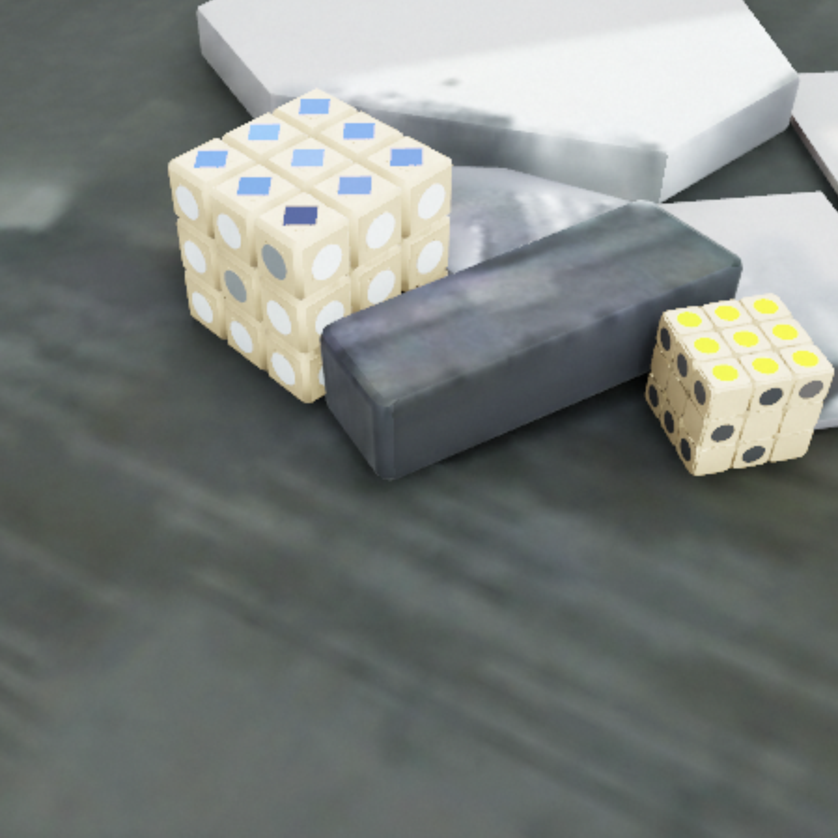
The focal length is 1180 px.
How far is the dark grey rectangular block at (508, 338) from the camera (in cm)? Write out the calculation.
Physical size ≈ 11.7 cm
Edge pixels: (332, 414), (723, 247)
Size in pixels = √((723 − 332)² + (414 − 247)²) = 425 px
Distance = focal length × physical size ÷ size in pixels = 1180 × 11.7 ÷ 425 = 32.5 cm
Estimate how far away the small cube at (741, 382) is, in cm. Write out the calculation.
Physical size ≈ 5.0 cm
Edge pixels: (646, 399), (832, 367)
Size in pixels = √((832 − 646)² + (399 − 367)²) = 189 px
Distance = focal length × physical size ÷ size in pixels = 1180 × 5.0 ÷ 189 = 31.2 cm
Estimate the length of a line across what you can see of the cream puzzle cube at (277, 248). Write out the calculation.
Physical size ≈ 8.2 cm
Edge pixels: (201, 323), (399, 131)
Size in pixels = √((399 − 201)² + (323 − 131)²) = 276 px
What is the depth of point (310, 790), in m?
0.255
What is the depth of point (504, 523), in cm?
30.3
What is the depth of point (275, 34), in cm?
45.2
